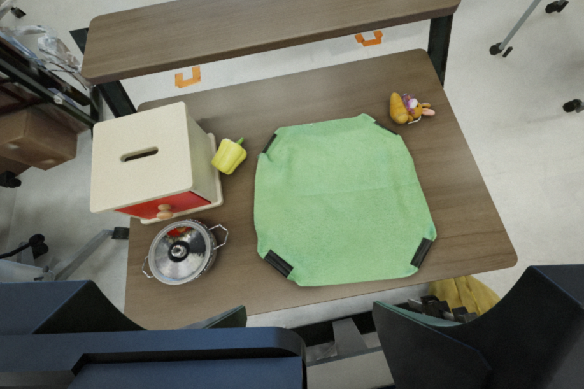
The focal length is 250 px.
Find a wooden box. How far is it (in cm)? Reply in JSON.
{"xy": [130, 170], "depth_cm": 36.7}
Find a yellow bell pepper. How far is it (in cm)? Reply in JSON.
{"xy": [226, 165], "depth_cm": 44.4}
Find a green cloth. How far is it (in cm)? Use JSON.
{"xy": [370, 212], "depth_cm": 43.0}
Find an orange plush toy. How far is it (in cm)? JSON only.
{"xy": [403, 113], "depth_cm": 46.0}
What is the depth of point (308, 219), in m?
0.43
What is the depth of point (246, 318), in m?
0.15
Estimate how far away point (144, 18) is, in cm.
44.7
